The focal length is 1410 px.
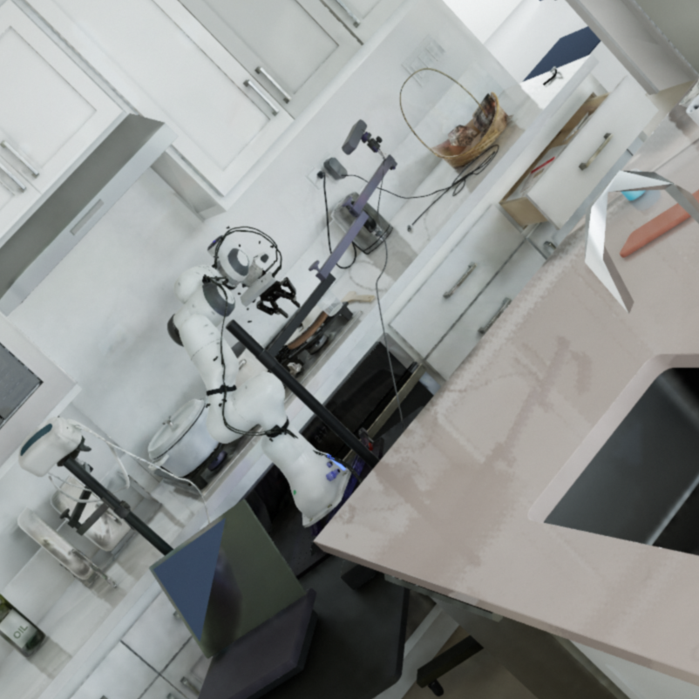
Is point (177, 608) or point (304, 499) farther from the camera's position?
point (304, 499)

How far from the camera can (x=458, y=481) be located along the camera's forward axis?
2.873 m

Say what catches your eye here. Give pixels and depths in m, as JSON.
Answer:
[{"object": "flat orange-brown bar", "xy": [643, 237], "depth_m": 3.066}, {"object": "laptop", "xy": [254, 639], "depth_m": 3.459}]

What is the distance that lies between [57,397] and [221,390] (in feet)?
1.756

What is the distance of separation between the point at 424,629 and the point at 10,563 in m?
1.363

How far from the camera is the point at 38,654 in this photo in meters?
4.278

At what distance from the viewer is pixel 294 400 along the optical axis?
13.916 ft

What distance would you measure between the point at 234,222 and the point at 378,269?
0.574 metres

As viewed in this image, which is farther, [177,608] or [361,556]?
[177,608]

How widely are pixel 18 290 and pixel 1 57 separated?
754 mm

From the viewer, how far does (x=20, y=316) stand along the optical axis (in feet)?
15.000

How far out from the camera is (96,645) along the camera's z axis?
4.017m

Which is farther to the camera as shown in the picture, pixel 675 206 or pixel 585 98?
pixel 585 98

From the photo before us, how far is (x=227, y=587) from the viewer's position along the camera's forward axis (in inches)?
137.76

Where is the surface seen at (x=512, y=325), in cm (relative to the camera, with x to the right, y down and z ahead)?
(38.2, -5.6, 331.1)

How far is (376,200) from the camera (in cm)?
502.6

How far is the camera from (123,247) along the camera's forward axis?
4.697 meters

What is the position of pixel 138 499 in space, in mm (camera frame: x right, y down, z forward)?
(-710, 505, 4704)
